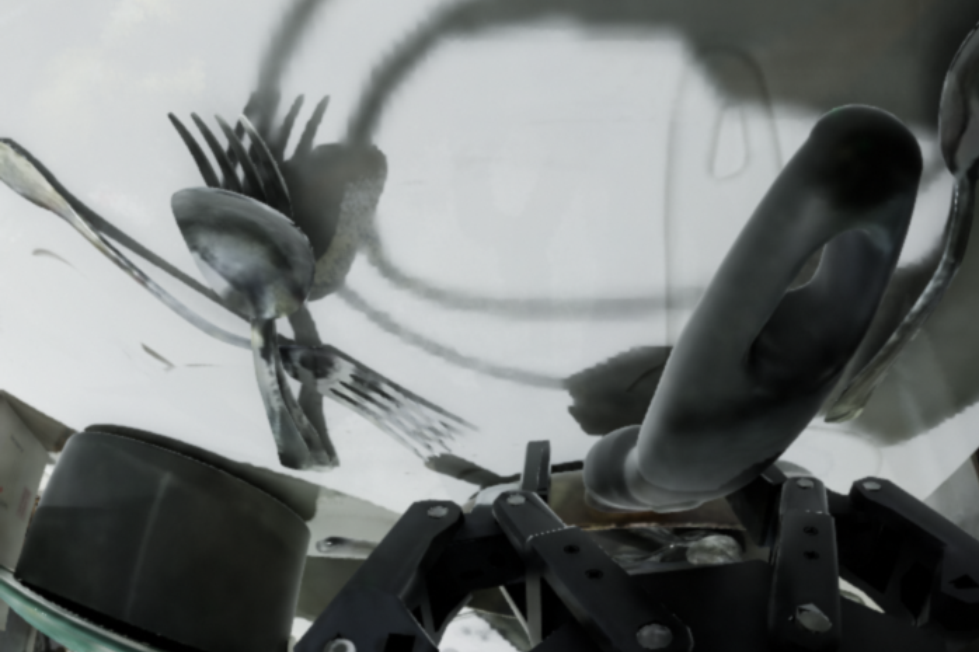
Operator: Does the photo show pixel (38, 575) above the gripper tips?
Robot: No.
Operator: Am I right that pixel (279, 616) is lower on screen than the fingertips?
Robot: Yes.
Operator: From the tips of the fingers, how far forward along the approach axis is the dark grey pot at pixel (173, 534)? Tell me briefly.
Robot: Approximately 0.3 inches.
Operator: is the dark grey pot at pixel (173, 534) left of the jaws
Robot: yes
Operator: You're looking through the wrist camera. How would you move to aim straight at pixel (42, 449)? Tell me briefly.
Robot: The offset is 16.8 inches to the left and 2.7 inches down.
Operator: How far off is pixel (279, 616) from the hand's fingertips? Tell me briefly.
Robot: It measures 8.8 inches.
